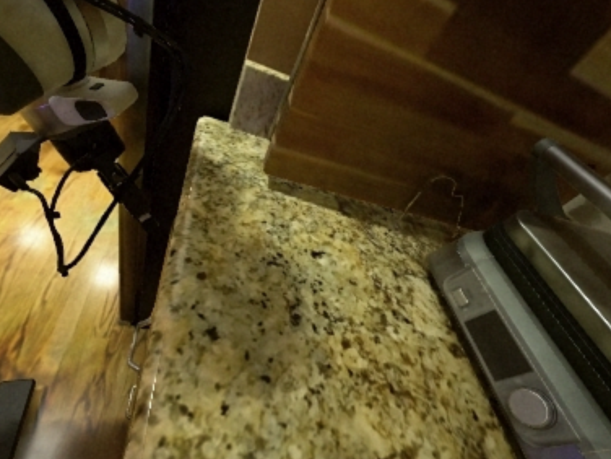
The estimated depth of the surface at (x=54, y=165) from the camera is 129.6 centimetres.
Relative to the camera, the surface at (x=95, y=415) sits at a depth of 80.8 centimetres.
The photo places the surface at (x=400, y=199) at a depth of 45.5 centimetres.
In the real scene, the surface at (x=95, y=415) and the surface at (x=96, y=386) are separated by 8.1 centimetres, point to point.
